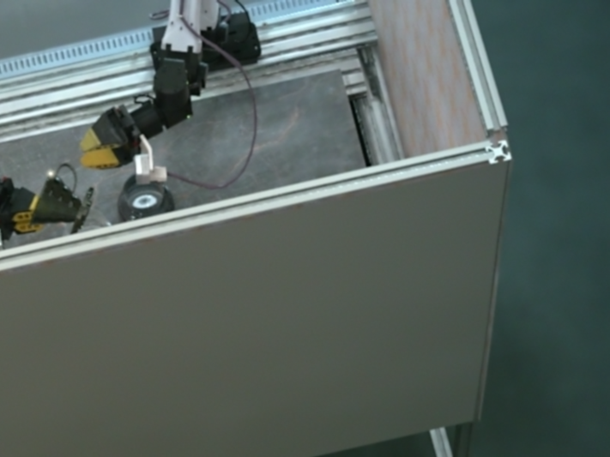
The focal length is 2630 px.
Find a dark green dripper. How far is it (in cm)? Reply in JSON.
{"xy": [61, 201], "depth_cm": 442.9}
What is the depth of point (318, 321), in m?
4.05
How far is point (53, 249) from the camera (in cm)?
368.2
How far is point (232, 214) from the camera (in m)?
3.67
